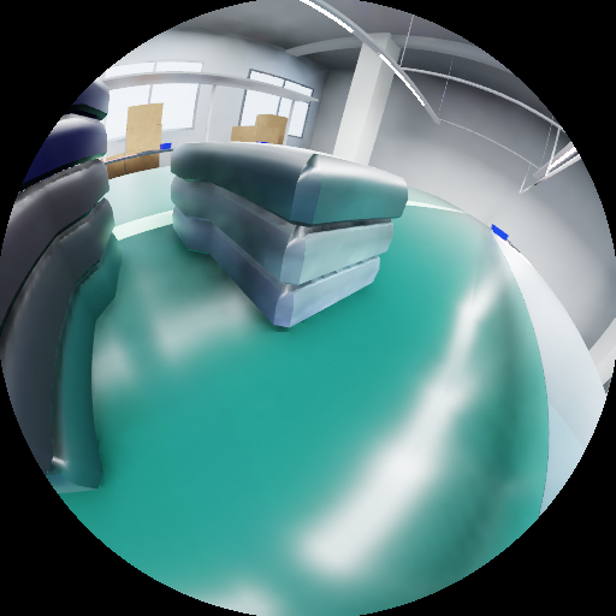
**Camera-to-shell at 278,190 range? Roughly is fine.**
6cm

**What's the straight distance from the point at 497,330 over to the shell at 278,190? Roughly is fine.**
20cm

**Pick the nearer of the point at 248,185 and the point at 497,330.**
the point at 248,185

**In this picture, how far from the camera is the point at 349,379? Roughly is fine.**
8cm

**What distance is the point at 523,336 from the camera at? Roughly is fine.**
15cm

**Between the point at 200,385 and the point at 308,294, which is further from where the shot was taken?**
the point at 308,294

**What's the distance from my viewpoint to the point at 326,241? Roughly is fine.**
7cm

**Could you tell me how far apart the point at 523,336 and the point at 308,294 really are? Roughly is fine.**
24cm

